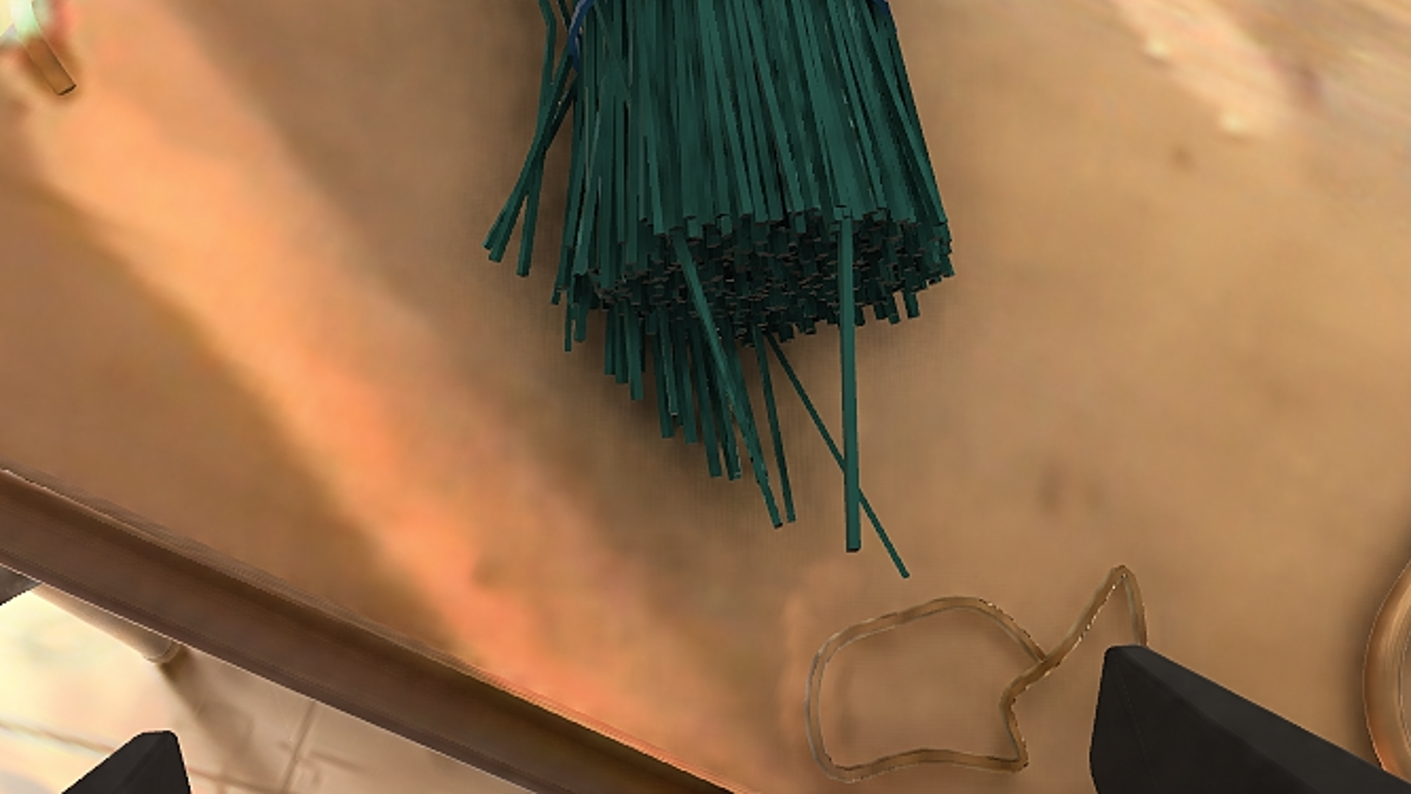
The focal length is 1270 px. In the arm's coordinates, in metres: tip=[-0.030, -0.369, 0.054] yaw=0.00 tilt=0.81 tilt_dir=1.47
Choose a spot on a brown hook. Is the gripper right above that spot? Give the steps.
Brown hook: at (1407, 767)
Where the gripper would land: (591, 767)
Error right in the image ≈ 0.099 m
Error up in the image ≈ -0.007 m
Image right, in the arm's axes = (cos(yaw), sin(yaw)) = (cos(0.00), sin(0.00)) = (1.000, 0.000)
Image up, in the arm's axes = (-sin(yaw), cos(yaw)) = (0.000, 1.000)
Move = error right · image right + error up · image up = 0.099 · (1.000, 0.000) + (-0.007) · (0.000, 1.000) = (0.099, -0.007) m
Goal = tip + move = (-0.030, -0.369) + (0.099, -0.007) = (0.069, -0.376) m
Distance to move = √(0.099² + (-0.007)²) = 0.099 m
Lined up (within 0.02 m)? 0.099 ≥ 0.02, so no
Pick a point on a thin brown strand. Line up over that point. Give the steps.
Thin brown strand: at (1067, 646)
Where the gripper would land: (591, 767)
Error right in the image ≈ 0.059 m
Error up in the image ≈ 0.010 m
Image right, in the arm's axes = (cos(yaw), sin(yaw)) = (cos(0.00), sin(0.00)) = (1.000, 0.000)
Image up, in the arm's axes = (-sin(yaw), cos(yaw)) = (0.000, 1.000)
Move = error right · image right + error up · image up = 0.059 · (1.000, 0.000) + 0.010 · (0.000, 1.000) = (0.059, 0.010) m
Goal = tip + move = (-0.030, -0.369) + (0.059, 0.010) = (0.029, -0.359) m
Distance to move = √(0.059² + 0.010²) = 0.060 m
Lined up before the move (within 0.02 m)? 0.060 ≥ 0.02, so no
